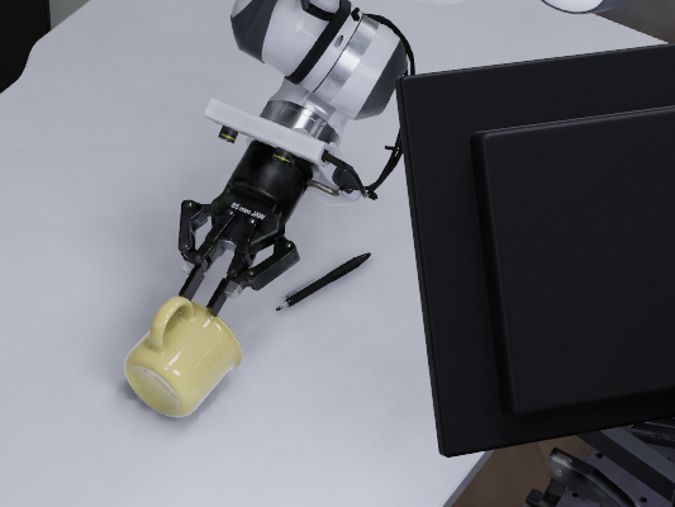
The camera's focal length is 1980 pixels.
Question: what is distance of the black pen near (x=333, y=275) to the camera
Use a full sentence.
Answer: The estimated depth of the black pen near (x=333, y=275) from the camera is 2.19 m.

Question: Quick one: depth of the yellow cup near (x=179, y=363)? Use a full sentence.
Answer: The camera is separated from the yellow cup near (x=179, y=363) by 1.98 m.

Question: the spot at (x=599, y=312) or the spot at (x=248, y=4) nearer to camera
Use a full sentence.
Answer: When the spot at (x=599, y=312) and the spot at (x=248, y=4) are compared by distance to the camera, the closer is the spot at (x=599, y=312).

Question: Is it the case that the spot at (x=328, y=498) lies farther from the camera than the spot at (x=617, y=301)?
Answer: Yes.

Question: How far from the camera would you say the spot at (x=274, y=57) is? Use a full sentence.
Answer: Seen from the camera, the spot at (x=274, y=57) lies at a depth of 1.98 m.

